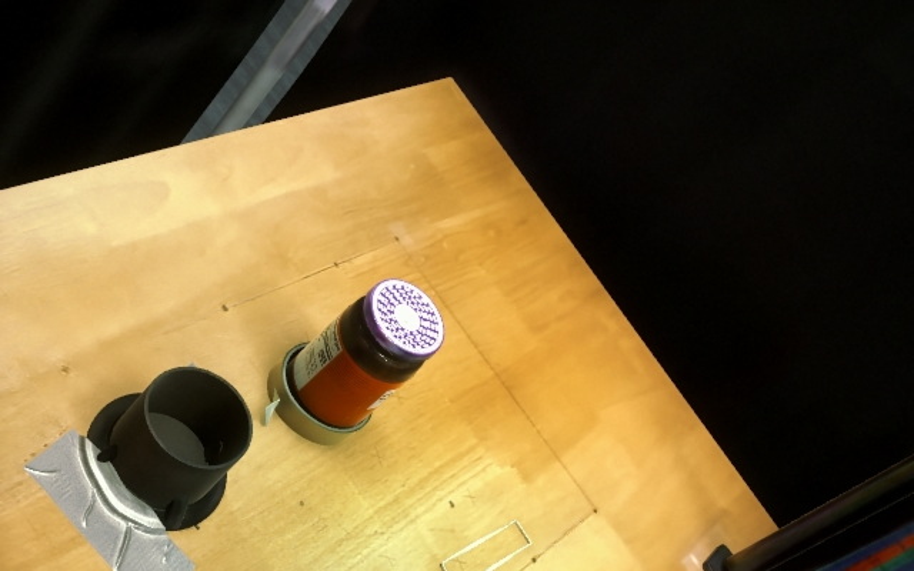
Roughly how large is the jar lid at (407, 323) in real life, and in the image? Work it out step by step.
Real size ≈ 6.5 cm
Opposite edges: (372, 288), (435, 351)
Size in the image = √((435 − 372)² + (351 − 288)²) = 89 px
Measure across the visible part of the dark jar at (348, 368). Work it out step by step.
Real size ≈ 7.0 cm
Opposite edges: (318, 335), (381, 404)
Size in the image = √((381 − 318)² + (404 − 335)²) = 93 px
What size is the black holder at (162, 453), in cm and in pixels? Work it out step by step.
Real size ≈ 9.8 cm
Opposite edges: (128, 490), (234, 387)
Size in the image = √((234 − 128)² + (490 − 387)²) = 148 px
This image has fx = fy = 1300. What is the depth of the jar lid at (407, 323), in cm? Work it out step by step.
Depth = focal length × real size ÷ size in the image = 1300 × 6.5 ÷ 89 = 94.9 cm
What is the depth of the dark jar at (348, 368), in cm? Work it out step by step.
Depth = focal length × real size ÷ size in the image = 1300 × 7.0 ÷ 93 = 97.8 cm
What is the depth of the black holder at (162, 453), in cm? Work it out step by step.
Depth = focal length × real size ÷ size in the image = 1300 × 9.8 ÷ 148 = 86.1 cm
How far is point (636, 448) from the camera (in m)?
1.24
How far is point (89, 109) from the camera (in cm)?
155.4
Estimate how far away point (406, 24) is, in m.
1.41
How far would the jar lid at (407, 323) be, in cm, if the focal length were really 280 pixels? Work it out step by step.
Depth = focal length × real size ÷ size in the image = 280 × 6.5 ÷ 89 = 20.4 cm
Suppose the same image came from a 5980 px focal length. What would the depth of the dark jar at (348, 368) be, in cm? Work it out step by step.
Depth = focal length × real size ÷ size in the image = 5980 × 7.0 ÷ 93 = 450.1 cm
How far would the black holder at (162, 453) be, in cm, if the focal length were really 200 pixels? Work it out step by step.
Depth = focal length × real size ÷ size in the image = 200 × 9.8 ÷ 148 = 13.2 cm
